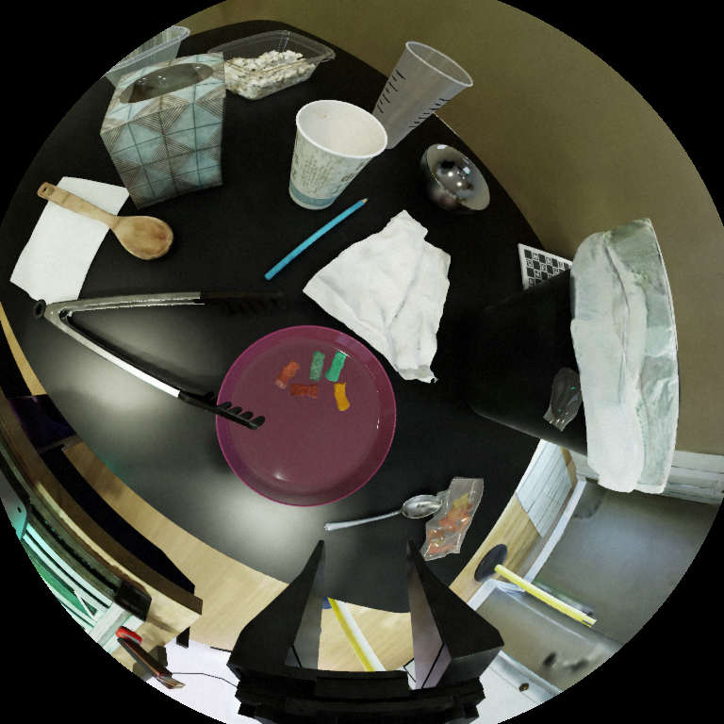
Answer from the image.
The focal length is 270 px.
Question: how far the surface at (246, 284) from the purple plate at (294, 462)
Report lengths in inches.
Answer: 7.6

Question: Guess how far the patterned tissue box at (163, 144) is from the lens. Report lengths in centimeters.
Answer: 13.0

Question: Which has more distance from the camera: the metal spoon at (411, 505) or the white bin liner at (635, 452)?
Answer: metal spoon

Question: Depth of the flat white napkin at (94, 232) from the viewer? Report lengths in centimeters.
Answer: 16.9

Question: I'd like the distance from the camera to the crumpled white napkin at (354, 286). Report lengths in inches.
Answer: 11.5

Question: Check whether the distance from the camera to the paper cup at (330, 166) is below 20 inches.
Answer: Yes

